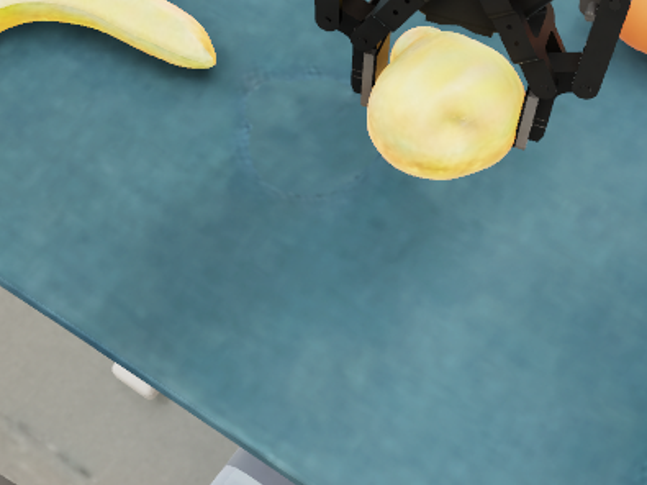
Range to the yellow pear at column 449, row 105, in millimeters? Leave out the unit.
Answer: 452
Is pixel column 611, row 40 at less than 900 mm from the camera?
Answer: yes
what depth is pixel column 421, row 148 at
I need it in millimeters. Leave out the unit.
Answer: 460
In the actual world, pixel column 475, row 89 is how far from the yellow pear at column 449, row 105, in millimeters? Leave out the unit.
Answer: 14
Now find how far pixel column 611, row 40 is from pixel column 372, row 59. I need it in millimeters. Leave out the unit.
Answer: 114
